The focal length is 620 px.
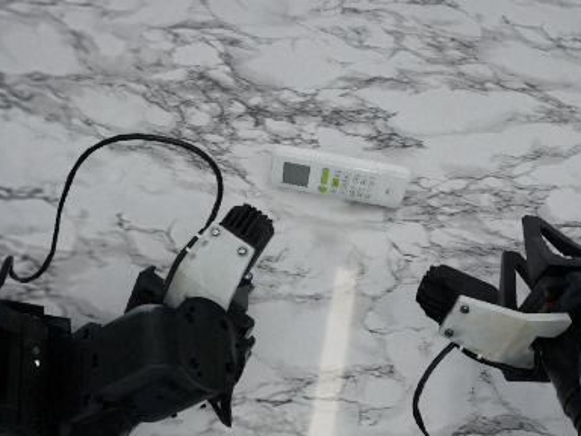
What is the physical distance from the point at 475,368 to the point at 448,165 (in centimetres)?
23.0

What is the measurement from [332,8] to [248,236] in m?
0.46

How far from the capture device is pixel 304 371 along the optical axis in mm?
546

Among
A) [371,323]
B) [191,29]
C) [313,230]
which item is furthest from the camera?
[191,29]

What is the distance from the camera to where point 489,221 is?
25.26 inches

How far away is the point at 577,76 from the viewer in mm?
766

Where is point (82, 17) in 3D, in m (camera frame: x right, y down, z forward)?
(-0.252, -0.243, 0.760)

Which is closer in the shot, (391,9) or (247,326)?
(247,326)

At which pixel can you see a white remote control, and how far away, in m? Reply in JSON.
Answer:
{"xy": [301, 168], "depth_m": 0.613}

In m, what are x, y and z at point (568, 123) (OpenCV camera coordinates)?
(0.333, -0.113, 0.723)

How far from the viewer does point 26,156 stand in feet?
2.13

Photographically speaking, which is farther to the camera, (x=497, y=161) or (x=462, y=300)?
(x=497, y=161)

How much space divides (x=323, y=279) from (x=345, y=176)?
0.341 feet

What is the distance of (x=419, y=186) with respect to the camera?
0.66 metres

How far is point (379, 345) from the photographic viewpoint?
0.56 meters

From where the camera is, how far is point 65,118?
0.68 meters

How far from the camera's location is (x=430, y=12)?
80.9 centimetres

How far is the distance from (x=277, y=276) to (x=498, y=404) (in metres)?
0.23
